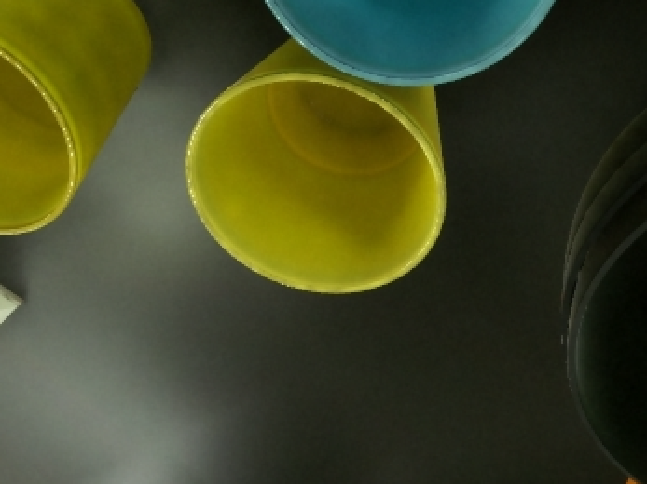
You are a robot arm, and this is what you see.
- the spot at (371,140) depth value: 28.4 cm.
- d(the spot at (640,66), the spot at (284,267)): 14.5 cm.
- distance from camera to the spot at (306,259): 24.4 cm.
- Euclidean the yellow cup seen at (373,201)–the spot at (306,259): 3.3 cm.
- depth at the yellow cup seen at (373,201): 25.8 cm.
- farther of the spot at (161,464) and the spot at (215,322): The spot at (161,464).
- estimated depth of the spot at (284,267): 24.1 cm.
